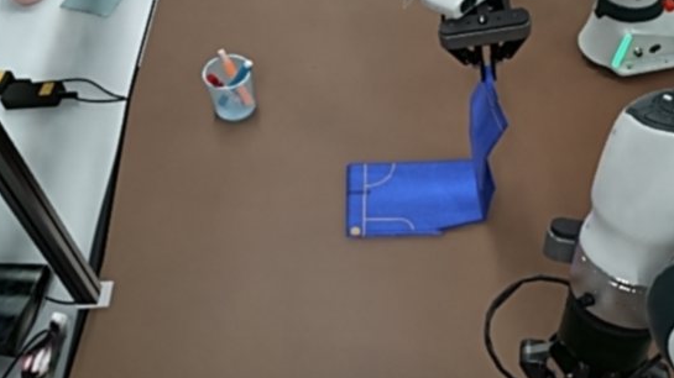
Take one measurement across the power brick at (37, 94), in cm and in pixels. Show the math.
Physical span ≈ 11.5 cm
Endpoints: (1, 97), (58, 93)
Apparent span = √((58 - 1)² + (97 - 93)²) = 57 px
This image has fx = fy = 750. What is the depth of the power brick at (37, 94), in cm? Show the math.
Distance = focal length · physical span / apparent span = 750 · 11.5 / 57 = 151.3 cm
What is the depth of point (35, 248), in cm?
132.4
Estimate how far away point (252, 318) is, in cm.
121.8
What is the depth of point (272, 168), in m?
1.413
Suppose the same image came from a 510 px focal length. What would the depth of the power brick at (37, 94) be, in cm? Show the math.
Distance = focal length · physical span / apparent span = 510 · 11.5 / 57 = 102.9 cm
